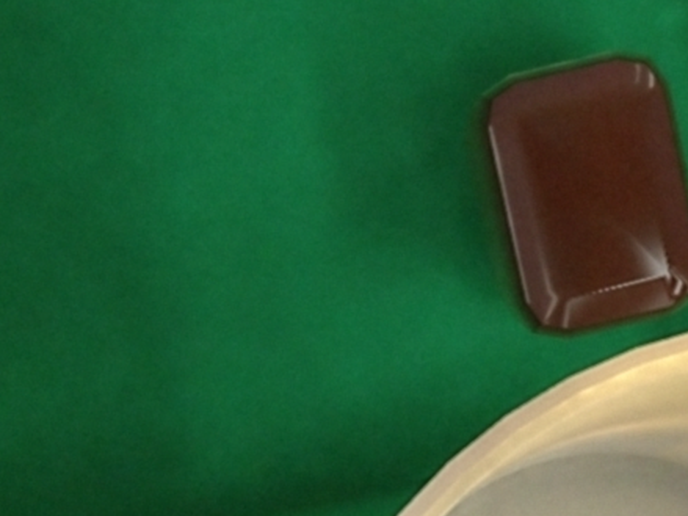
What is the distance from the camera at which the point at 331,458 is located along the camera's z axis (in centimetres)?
41.7

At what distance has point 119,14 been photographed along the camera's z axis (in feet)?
1.367

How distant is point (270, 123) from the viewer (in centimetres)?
41.6

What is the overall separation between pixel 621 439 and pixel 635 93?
0.145 metres

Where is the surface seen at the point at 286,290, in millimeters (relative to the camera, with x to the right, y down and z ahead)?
(-13, 8, 417)

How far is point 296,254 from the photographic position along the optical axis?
416 mm

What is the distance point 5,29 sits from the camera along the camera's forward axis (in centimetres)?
41.7

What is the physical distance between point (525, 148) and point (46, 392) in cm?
13.8

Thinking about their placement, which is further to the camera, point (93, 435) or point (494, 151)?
point (93, 435)

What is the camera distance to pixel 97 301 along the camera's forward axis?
418 mm

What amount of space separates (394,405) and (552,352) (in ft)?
0.125

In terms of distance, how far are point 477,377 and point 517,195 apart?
0.081m

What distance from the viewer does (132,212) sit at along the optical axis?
0.417 m

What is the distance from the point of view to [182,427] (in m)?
0.418

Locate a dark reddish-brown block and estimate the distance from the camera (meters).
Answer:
(616, 228), 0.343 meters

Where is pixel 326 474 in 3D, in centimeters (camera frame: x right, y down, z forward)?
(-0.4, 5.0, 41.7)
